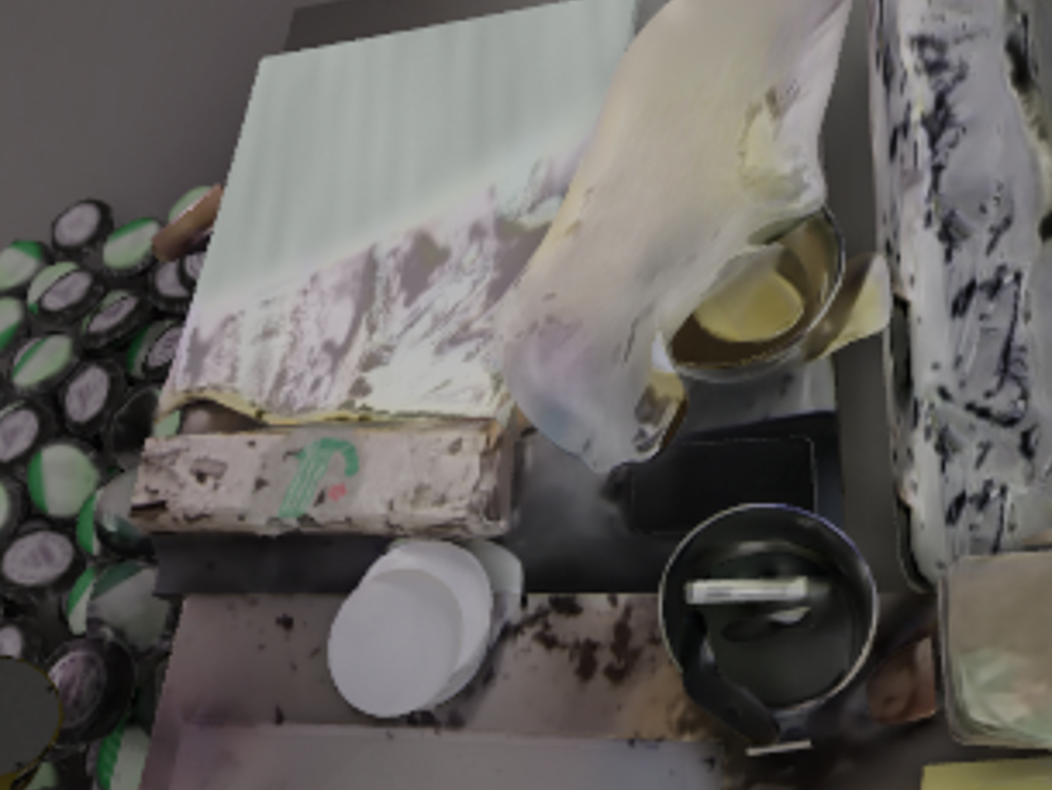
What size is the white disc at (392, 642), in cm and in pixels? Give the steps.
True size ≈ 13.4 cm
Edges: (341, 694), (447, 588)
Size in pixels = √((447 - 341)² + (694 - 588)²) = 150 px
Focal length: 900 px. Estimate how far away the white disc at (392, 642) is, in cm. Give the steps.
Distance from the camera = focal length · true size / size in pixels = 900 · 13.4 / 150 = 80.4 cm
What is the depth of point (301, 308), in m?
1.019
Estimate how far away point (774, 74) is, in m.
0.895
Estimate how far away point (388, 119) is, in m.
1.107
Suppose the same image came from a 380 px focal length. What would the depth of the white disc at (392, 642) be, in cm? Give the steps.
Distance from the camera = focal length · true size / size in pixels = 380 · 13.4 / 150 = 33.9 cm
